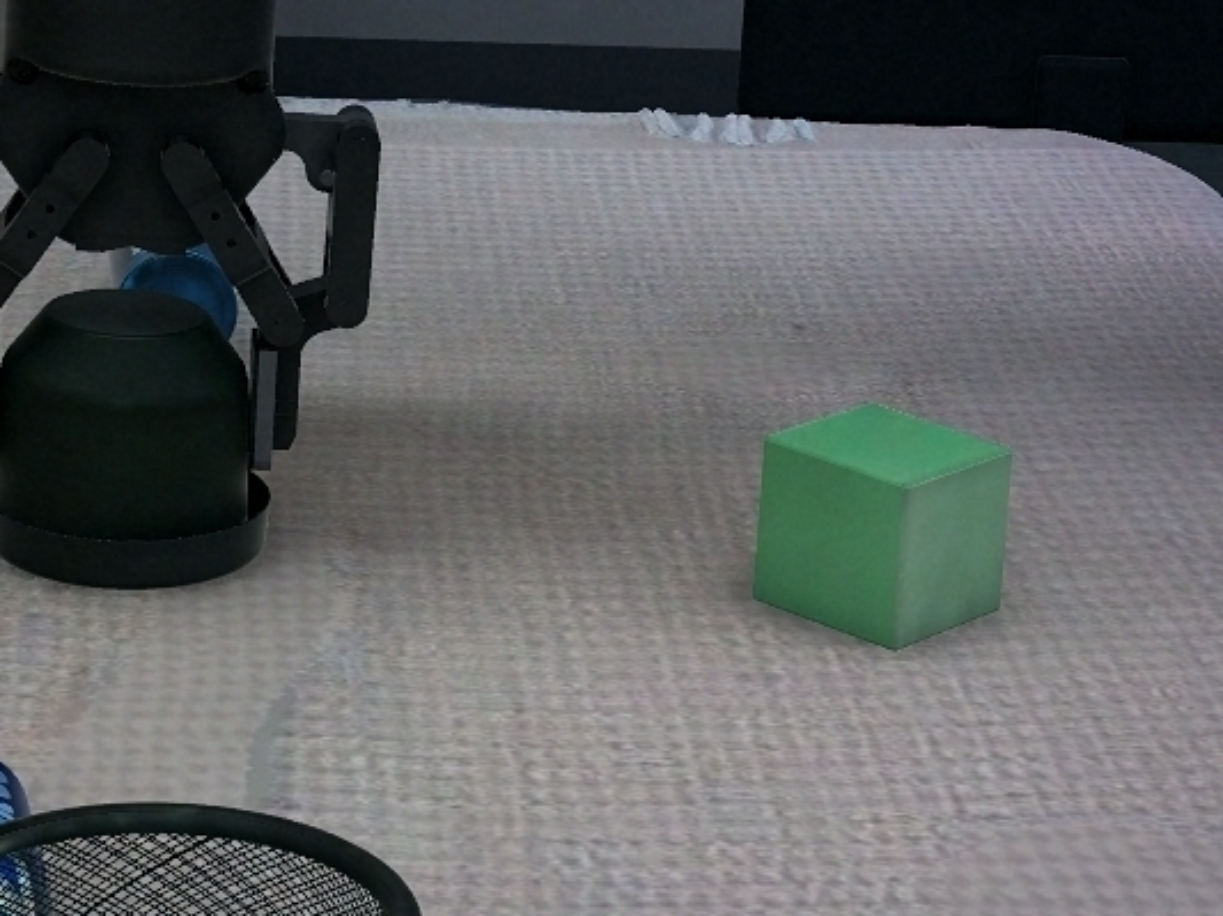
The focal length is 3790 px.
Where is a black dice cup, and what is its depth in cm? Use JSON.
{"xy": [166, 453], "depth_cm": 106.3}
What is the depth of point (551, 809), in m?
0.948
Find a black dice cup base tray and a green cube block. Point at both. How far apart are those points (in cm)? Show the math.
Black dice cup base tray: pixel (145, 559), depth ~ 106.6 cm
Green cube block: pixel (870, 501), depth ~ 105.2 cm
Difference in the image plane ~ 20.3 cm
Depth difference = 106.6 - 105.2 = 1.4 cm
Total distance = sqrt(difference in the image plane**2 + depth difference**2) = sqrt(20.3**2 + 1.4**2) = 20.3 cm
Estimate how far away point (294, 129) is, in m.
1.064
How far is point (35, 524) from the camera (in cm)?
107.1
